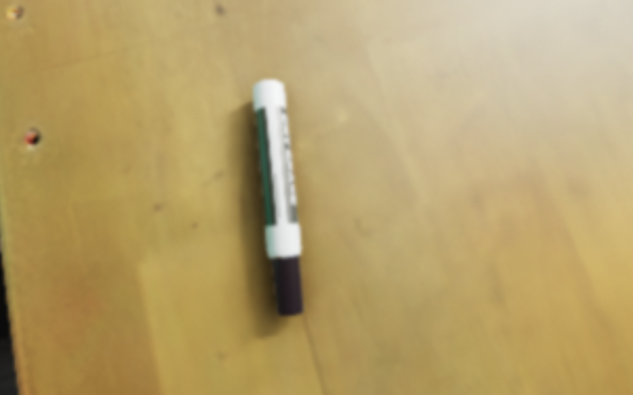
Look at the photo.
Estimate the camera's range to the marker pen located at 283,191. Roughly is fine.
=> Approx. 8 in.
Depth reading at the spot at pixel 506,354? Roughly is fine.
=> Approx. 8 in.
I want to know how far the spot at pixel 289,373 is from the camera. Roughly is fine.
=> Approx. 8 in.
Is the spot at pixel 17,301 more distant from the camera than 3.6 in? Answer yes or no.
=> Yes.
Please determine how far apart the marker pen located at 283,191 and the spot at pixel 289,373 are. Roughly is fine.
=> Approx. 4 in.
